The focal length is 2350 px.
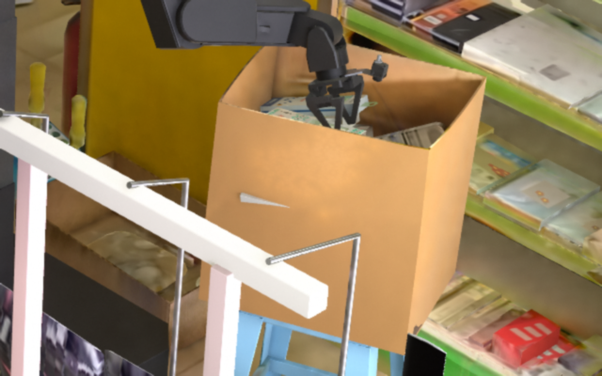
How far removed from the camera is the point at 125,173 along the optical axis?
5.35m

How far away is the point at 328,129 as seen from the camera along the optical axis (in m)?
4.06

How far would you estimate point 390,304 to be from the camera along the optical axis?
4.19m

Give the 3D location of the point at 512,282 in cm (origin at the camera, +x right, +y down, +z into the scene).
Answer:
(45.1, 20.2, 501.9)

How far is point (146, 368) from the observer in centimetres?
452.4

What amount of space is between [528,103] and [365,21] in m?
0.41

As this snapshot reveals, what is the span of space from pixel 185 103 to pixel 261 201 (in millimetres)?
1021

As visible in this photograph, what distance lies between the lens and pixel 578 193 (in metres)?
4.72

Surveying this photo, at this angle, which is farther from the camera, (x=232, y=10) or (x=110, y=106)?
(x=110, y=106)

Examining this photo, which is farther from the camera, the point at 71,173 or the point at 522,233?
the point at 522,233

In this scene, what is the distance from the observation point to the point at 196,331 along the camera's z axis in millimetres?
5010

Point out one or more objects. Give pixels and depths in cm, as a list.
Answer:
- pale blue notebooks [544,196]: 469.2 cm

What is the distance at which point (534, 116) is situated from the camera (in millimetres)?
4519

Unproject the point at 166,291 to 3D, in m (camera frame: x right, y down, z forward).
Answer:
(-0.297, 0.229, 5.168)

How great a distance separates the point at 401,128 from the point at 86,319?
74.9 centimetres

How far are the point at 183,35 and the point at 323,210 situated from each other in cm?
40.4

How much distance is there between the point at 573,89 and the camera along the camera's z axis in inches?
178.12

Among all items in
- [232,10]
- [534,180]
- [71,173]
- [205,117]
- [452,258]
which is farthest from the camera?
[205,117]
